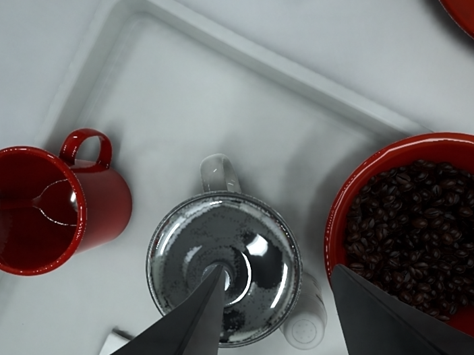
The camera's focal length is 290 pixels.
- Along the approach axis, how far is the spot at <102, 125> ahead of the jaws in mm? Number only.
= 179
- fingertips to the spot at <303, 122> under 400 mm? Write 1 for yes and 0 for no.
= 1
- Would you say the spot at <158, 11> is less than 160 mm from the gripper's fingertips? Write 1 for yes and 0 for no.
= 0
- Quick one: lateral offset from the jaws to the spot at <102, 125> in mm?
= left: 154
